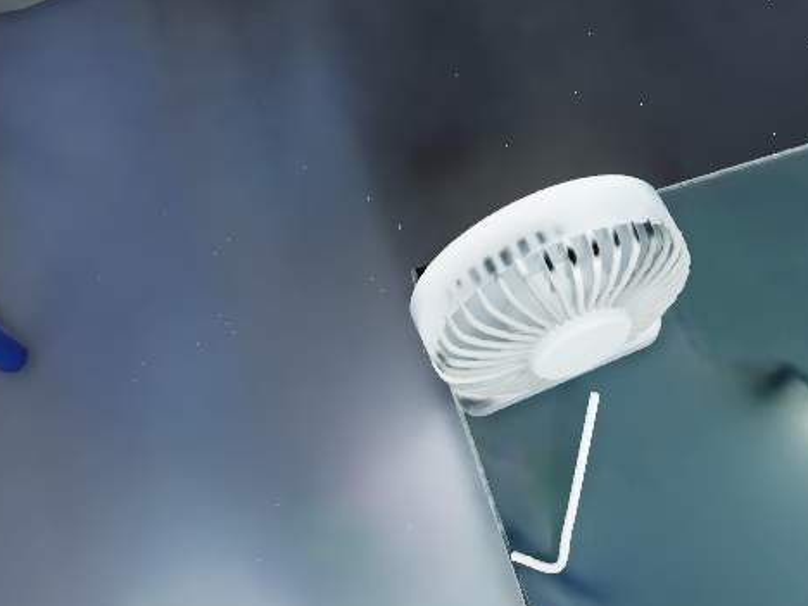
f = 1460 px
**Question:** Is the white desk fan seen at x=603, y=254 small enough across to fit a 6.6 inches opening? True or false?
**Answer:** true

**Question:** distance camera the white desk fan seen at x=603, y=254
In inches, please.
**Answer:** 27.5 inches

